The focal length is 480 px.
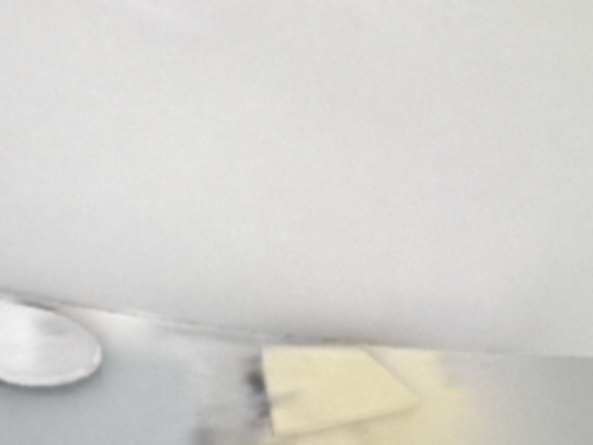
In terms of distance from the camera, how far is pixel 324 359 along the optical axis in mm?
354

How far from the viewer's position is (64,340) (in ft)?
0.872

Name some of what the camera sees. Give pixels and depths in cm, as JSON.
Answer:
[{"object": "yellow note", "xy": [336, 386], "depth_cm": 33.7}]

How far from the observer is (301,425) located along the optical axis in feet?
0.984

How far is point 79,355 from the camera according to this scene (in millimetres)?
266

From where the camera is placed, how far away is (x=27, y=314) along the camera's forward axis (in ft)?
0.882

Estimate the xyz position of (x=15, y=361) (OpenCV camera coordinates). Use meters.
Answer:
(-0.167, 0.085, 0.242)

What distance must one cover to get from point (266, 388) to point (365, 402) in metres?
0.075

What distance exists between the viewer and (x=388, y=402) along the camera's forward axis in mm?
340

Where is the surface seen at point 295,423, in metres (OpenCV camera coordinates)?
(0.002, 0.134, 0.300)

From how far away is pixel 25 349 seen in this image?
0.248m

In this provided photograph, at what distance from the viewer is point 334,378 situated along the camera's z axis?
34.3cm

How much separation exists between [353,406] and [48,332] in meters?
0.216

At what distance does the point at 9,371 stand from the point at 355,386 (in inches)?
9.52
